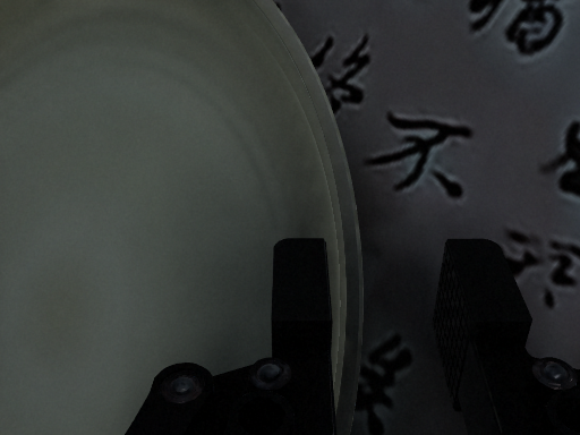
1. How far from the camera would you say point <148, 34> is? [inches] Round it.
Somewhere near 7 in.
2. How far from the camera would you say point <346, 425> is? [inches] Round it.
Somewhere near 4 in.
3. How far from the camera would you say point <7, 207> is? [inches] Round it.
Somewhere near 8 in.
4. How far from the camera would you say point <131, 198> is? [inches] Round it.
Somewhere near 7 in.
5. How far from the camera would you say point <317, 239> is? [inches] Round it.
Somewhere near 4 in.
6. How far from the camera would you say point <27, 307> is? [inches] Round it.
Somewhere near 7 in.
